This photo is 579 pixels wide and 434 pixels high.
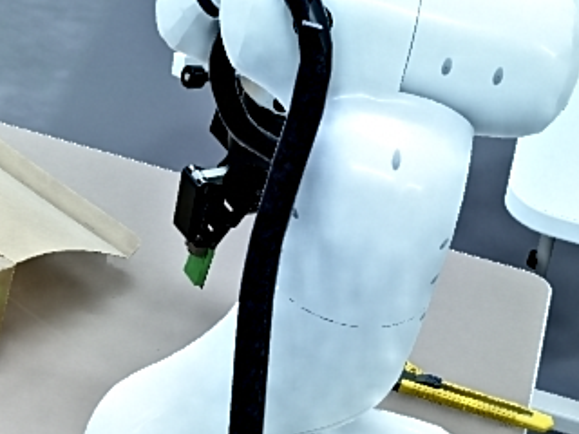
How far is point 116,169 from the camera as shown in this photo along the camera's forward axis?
2683 mm

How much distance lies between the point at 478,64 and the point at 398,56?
1.90 inches

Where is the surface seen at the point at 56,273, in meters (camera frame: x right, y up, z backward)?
(-0.199, -0.049, -2.500)

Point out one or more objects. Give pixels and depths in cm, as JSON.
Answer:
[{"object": "yellow utility knife", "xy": [408, 377], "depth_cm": 246.2}]

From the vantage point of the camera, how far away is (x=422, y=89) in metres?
1.75

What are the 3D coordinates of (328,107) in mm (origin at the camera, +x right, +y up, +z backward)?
(23, 65, -1741)

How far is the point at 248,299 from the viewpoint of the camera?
171.8cm

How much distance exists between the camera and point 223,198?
2.35 metres

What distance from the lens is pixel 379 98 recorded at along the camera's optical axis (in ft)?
5.72

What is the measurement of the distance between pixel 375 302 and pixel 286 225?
7.6cm

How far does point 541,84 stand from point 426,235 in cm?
11.7

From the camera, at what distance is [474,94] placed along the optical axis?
1.75 metres

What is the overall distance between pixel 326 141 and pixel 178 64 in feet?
2.15

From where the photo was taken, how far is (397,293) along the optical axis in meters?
1.75

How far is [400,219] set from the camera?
1.72 m
